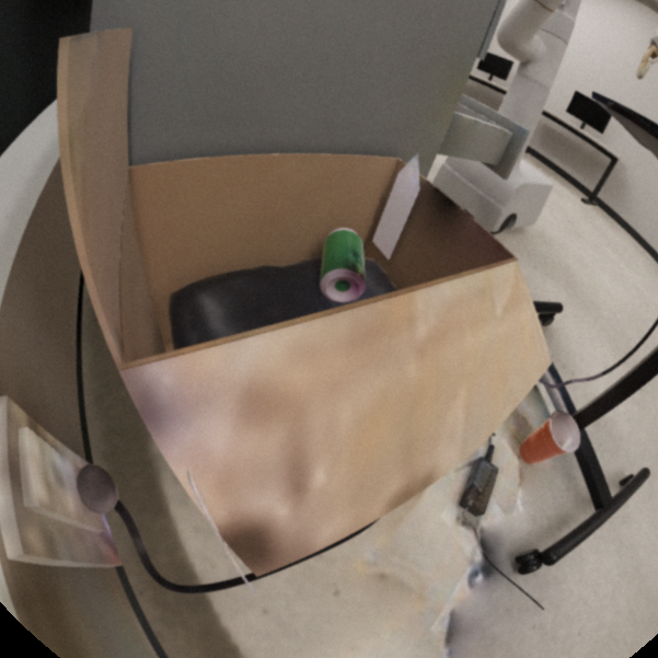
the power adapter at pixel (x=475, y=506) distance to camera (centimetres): 47.0
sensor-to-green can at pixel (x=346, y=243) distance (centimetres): 46.6
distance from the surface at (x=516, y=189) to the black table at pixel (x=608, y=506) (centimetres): 107.6
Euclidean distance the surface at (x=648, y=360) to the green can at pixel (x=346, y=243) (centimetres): 60.5
